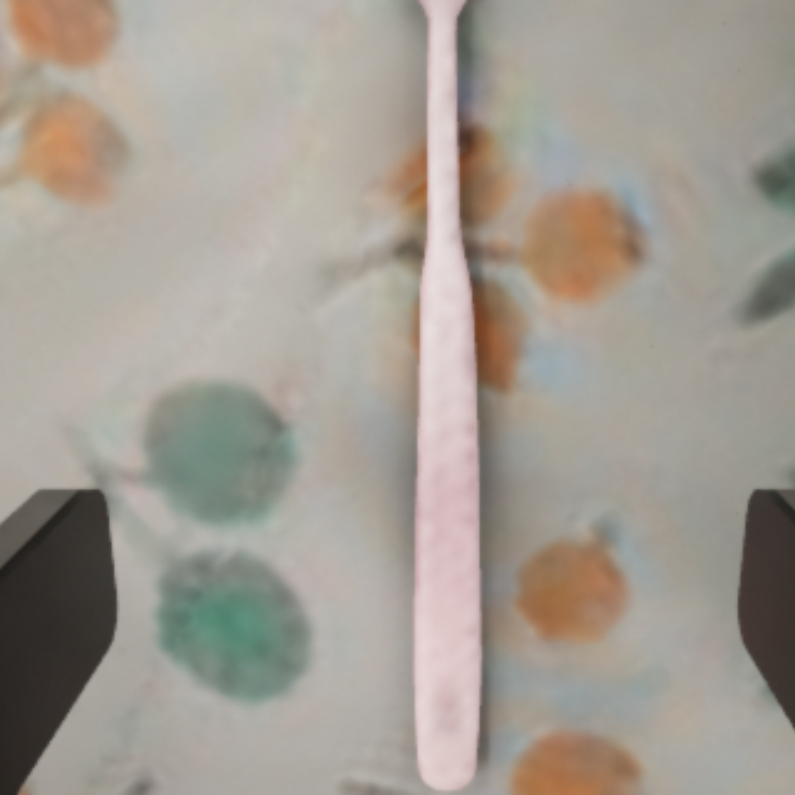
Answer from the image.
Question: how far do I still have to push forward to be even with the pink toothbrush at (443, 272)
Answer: 5.2 cm along the approach axis.

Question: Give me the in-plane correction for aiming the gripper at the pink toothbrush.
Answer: Translate 0.2 cm right and 2.9 cm up.

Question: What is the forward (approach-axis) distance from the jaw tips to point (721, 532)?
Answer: 5.9 cm or so.

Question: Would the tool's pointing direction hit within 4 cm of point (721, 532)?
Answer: No

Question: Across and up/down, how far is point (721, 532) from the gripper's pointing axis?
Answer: It's 6.0 cm right and 2.6 cm down in the gripper's frame.

